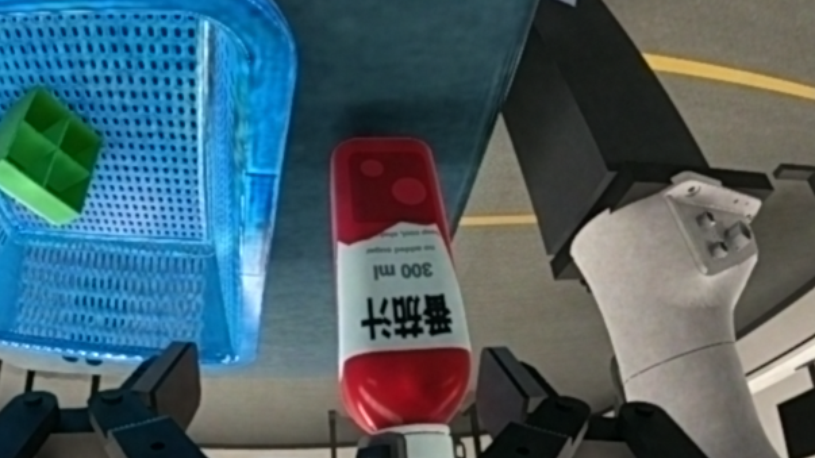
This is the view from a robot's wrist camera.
### For the tool to point directly at the blue basket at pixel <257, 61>, does it move up or down in the camera picture?
up

### Quick one: lateral offset from the jaws to the blue basket?
left: 0.025 m

### fingertips to the red white juice bottle at pixel <371, 207>, forward component along the approach axis only?
0.115 m

### Are my finger tips less than 0.6 m off from the green compartment box at pixel <20, 162>? (yes/no)
yes

### For a student exercise: find the displacement, in the gripper frame, from the fingertips to the spot at pixel <84, 49>.
left: 0.145 m / up: 0.131 m / forward: 0.115 m

### How far away from the fingertips is the spot at pixel <146, 210>?
0.283 m

### How much up-down offset separates the red white juice bottle at pixel <371, 207> from the TCP's approach line in the tool frame?
up: 0.038 m

### Would the gripper have to move left or right to meet the red white juice bottle at pixel <371, 207>?
right

